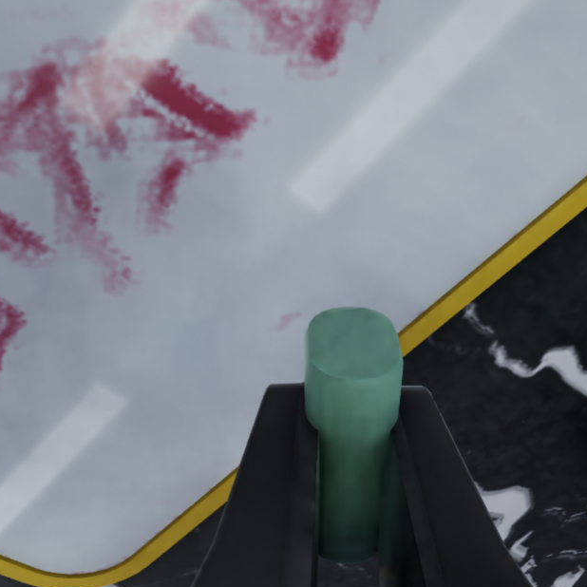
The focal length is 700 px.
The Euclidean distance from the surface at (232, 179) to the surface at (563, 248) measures 82 mm.
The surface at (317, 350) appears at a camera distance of 71 mm.
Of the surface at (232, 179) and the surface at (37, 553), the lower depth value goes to the surface at (232, 179).
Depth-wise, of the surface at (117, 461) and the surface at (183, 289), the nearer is the surface at (183, 289).
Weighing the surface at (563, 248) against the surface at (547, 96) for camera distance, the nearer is the surface at (547, 96).
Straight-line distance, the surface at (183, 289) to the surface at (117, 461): 54 mm.
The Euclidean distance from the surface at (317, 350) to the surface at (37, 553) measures 154 mm.
